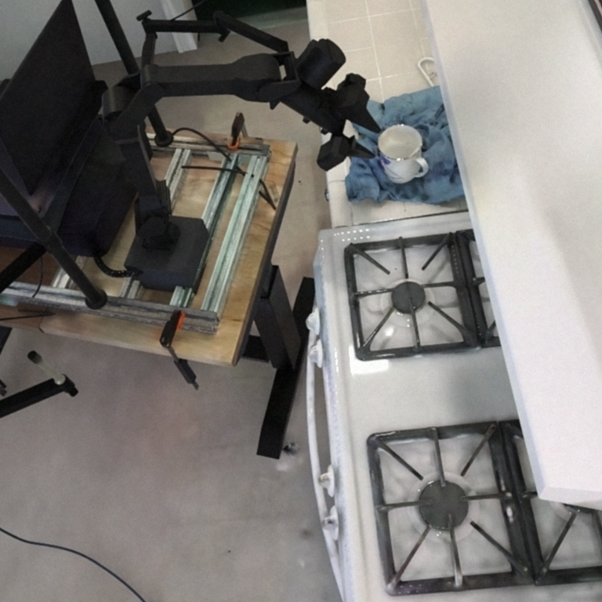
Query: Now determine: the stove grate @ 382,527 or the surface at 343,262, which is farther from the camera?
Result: the surface at 343,262
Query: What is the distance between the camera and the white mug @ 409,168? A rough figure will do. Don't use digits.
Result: one hundred forty-two centimetres
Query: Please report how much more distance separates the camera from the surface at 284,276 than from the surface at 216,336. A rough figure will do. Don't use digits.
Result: one hundred centimetres
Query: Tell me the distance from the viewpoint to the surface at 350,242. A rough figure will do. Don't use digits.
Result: one hundred forty-four centimetres
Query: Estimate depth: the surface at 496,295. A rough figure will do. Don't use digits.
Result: sixty-two centimetres
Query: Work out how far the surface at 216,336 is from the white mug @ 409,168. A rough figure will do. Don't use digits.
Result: fifty-four centimetres
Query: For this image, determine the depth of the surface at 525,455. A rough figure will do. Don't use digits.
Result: one hundred twenty-two centimetres
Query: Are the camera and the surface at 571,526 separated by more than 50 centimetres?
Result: yes
